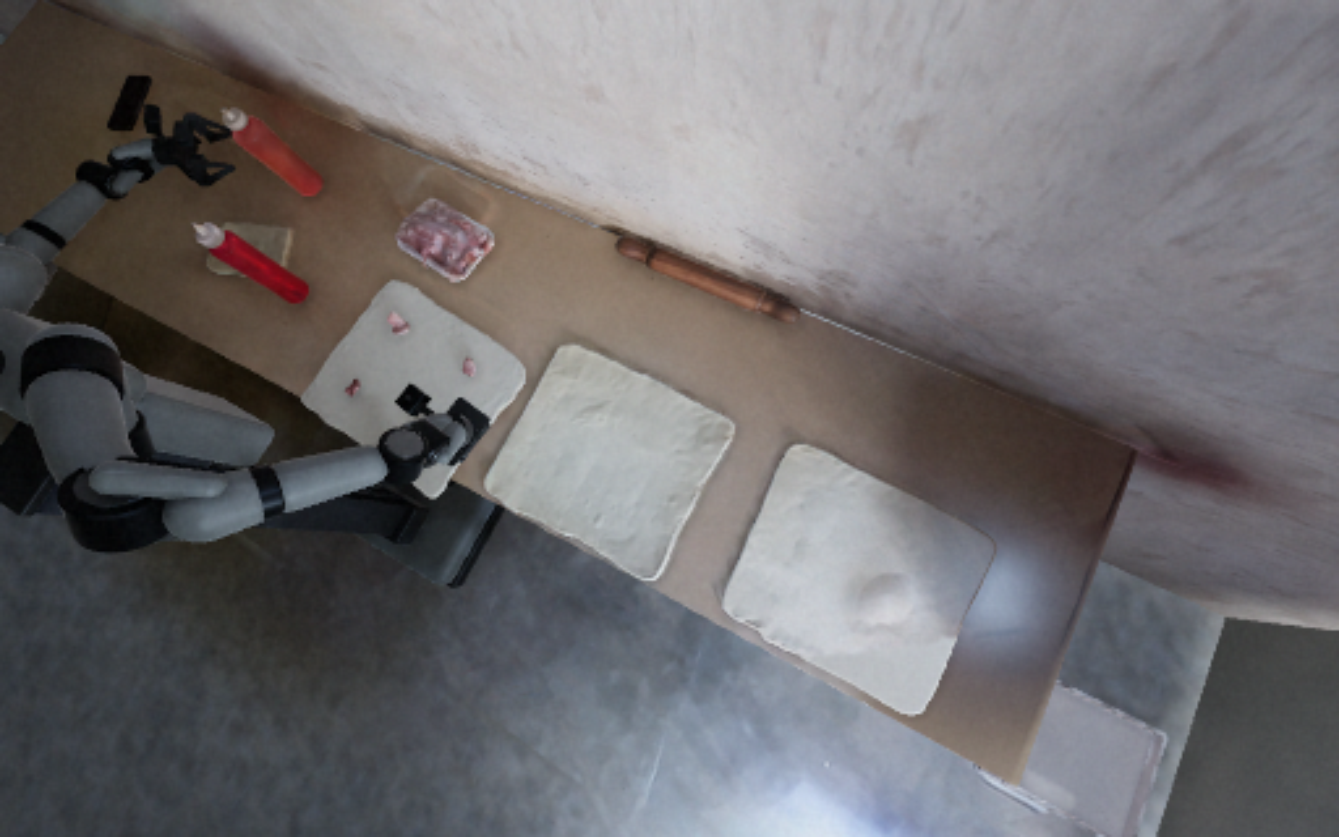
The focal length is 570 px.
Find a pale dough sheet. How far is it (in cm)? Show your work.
Location: (895, 563)
Edge pixels: (751, 527), (959, 629)
Size in the image = sqrt((959 - 751)**2 + (629 - 527)**2) = 232 px
Real size ~ 39.5 cm
Distance from the camera = focal length * real size / size in the image = 570 * 39.5 / 232 = 97.0 cm
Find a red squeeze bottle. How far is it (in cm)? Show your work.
Location: (283, 286)
Edge pixels: (222, 243), (305, 298)
Size in the image = sqrt((305 - 222)**2 + (298 - 243)**2) = 100 px
Real size ~ 20.1 cm
Distance from the camera = focal length * real size / size in the image = 570 * 20.1 / 100 = 114.6 cm
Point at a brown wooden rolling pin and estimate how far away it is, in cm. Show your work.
Location: (712, 281)
Edge pixels: (617, 242), (800, 319)
Size in the image = sqrt((800 - 617)**2 + (319 - 242)**2) = 199 px
Real size ~ 41.0 cm
Distance from the camera = focal length * real size / size in the image = 570 * 41.0 / 199 = 117.4 cm
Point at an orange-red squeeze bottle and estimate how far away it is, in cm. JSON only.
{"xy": [262, 137], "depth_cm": 119.7}
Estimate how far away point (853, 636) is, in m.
1.009
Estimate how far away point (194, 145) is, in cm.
125.7
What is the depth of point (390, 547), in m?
1.833
